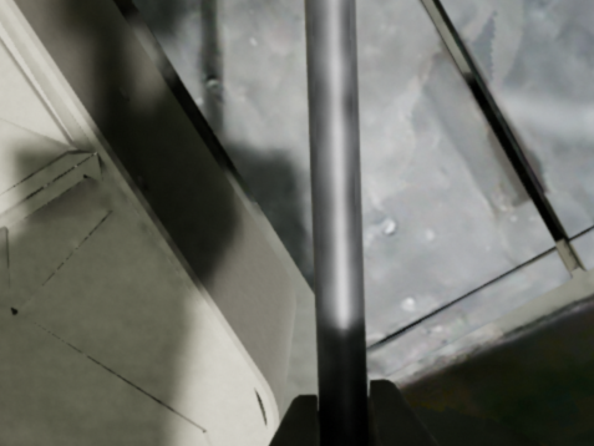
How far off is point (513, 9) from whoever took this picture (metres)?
0.266m.
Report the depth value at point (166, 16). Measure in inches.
10.7in.
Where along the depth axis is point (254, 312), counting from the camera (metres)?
0.449m.
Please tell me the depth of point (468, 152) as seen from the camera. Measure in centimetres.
27.8cm.
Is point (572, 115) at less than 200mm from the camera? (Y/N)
N.
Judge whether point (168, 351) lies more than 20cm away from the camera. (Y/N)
Y.
